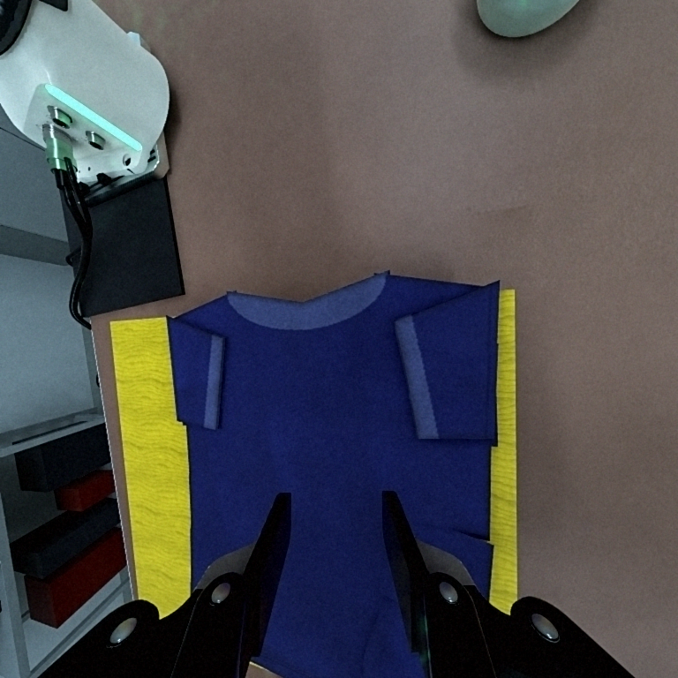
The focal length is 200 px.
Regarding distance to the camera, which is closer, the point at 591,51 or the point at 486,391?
the point at 486,391

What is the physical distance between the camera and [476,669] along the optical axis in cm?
3.9

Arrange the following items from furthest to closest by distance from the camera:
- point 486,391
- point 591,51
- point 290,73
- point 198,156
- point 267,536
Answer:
1. point 198,156
2. point 290,73
3. point 591,51
4. point 486,391
5. point 267,536

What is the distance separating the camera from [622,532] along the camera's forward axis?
0.20m

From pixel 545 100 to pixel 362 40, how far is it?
21.2 cm

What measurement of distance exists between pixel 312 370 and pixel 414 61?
0.36m

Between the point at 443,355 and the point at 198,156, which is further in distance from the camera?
the point at 198,156

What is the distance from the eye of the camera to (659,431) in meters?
0.19

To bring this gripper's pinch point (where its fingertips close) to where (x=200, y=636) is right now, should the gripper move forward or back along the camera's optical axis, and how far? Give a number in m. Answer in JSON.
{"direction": "back", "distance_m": 0.053}

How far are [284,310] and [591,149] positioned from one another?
1.087 feet

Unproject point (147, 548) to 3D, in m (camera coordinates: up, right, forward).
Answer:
(-0.261, -0.237, 0.250)

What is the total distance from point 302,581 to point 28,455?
182.0cm

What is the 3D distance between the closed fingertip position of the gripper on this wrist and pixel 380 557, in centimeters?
14.3

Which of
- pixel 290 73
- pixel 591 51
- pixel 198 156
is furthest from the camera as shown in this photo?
pixel 198 156

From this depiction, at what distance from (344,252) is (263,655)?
45.3cm

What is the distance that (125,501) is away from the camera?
0.37 metres

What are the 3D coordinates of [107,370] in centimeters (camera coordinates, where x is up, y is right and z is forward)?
(-5.6, -41.6, 36.2)

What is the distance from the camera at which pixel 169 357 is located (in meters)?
0.23

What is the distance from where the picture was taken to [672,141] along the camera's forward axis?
0.18 meters

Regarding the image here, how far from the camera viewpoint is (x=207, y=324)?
205 millimetres

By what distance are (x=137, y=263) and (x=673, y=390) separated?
675mm

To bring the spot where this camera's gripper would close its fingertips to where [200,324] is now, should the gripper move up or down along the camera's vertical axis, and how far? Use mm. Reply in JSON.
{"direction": "up", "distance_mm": 96}

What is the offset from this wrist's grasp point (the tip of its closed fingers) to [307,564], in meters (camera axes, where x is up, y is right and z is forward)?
(-0.137, -0.029, 0.098)

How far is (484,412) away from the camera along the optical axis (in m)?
0.15

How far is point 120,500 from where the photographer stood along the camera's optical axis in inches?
14.72

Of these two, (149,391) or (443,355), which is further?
(149,391)

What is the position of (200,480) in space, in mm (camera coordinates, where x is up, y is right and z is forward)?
(-154, -150, 219)
